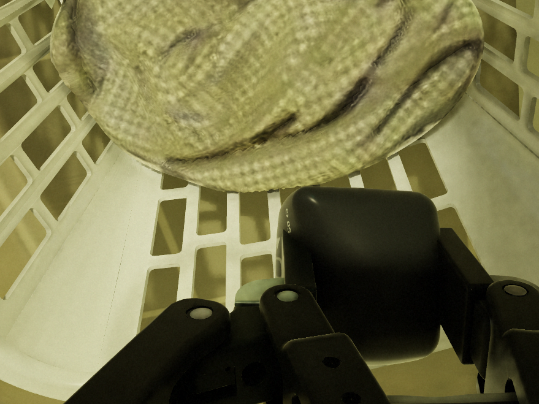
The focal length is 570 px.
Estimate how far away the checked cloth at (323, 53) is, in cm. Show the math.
True size ≈ 30.1 cm
Endpoints: (50, 53), (483, 53)
Apparent size = 483 - 50 = 433 px
Distance = focal length × true size / apparent size = 570 × 30.1 / 433 = 39.6 cm
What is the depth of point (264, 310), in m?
0.12
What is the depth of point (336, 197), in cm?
15.0
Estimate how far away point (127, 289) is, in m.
0.39
